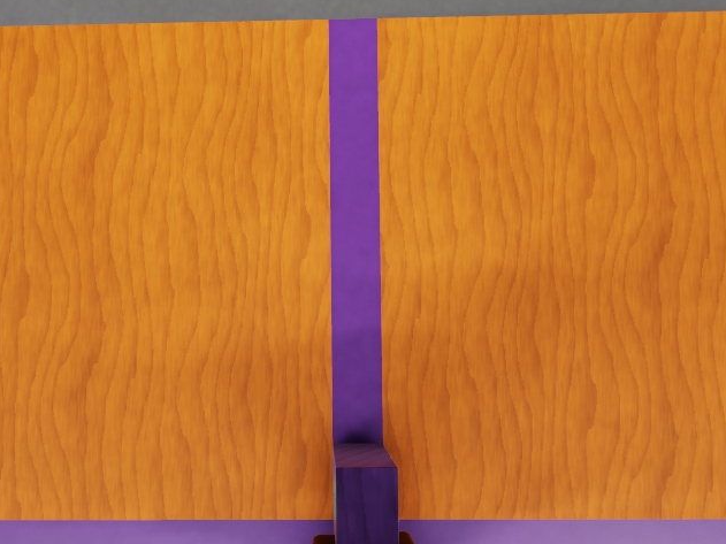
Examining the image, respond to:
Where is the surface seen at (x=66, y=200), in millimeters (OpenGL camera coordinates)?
(-86, 20, -134)

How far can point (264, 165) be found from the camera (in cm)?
14.0

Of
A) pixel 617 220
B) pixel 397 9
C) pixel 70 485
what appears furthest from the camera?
pixel 397 9

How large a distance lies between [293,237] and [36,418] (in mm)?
89

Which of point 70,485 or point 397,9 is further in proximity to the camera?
point 397,9

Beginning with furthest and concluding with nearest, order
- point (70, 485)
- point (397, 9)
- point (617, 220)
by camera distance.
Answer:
point (397, 9) → point (617, 220) → point (70, 485)

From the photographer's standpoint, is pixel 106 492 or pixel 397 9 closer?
pixel 106 492

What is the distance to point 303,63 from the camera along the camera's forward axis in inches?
5.74

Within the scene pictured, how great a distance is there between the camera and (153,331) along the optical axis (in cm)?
13.0

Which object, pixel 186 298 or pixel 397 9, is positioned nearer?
pixel 186 298

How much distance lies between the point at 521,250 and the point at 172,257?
0.099 m

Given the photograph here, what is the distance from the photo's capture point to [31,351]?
0.414 ft

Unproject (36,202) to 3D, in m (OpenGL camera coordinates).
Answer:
(-0.094, 0.020, -0.133)

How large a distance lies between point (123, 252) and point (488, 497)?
123 mm

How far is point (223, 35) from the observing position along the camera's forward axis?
0.145 metres

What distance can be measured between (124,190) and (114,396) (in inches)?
2.32

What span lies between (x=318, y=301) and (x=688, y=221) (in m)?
0.106

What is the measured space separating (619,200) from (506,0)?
18.8cm

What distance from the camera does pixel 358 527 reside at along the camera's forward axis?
103mm

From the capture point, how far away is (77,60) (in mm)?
140

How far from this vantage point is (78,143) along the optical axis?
136mm

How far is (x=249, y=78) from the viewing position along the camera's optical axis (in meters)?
0.144

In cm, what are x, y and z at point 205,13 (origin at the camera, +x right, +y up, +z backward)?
(-9.1, 14.5, -28.3)
